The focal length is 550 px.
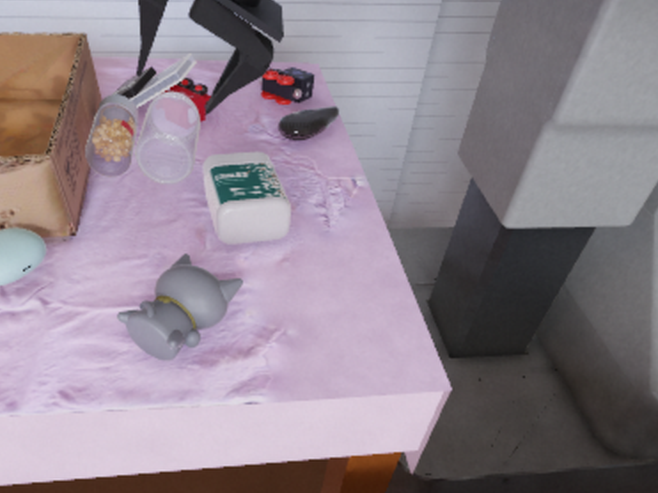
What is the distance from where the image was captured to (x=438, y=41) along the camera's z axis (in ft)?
3.423

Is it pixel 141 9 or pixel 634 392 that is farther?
pixel 634 392

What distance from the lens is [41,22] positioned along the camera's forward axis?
34.31 inches

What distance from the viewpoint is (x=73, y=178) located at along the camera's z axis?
1.511 feet

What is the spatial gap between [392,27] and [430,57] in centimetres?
10.6

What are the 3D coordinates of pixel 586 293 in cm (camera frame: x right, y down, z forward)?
(33.8, 7.0, 75.0)

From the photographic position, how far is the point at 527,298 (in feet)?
2.408

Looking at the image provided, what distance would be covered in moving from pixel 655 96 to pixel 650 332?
0.272m

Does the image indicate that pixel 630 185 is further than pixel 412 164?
No

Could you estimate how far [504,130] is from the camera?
0.628 meters

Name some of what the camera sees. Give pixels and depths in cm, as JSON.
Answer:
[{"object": "gray cat figurine", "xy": [158, 336], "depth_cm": 33.8}, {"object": "white green swab container", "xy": [263, 204], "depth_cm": 45.0}, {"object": "black toy train car", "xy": [270, 84], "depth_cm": 68.4}, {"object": "clear plastic jar", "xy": [171, 142], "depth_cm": 50.1}, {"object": "clear bottle", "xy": [116, 128], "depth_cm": 51.9}]

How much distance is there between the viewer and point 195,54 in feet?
3.103

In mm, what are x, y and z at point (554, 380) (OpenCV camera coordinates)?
(315, 195, 774)

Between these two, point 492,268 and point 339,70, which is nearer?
point 492,268

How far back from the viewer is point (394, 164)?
3.768 feet

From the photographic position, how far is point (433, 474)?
2.068ft

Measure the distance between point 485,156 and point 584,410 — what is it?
36.3 centimetres

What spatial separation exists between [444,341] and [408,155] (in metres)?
0.483
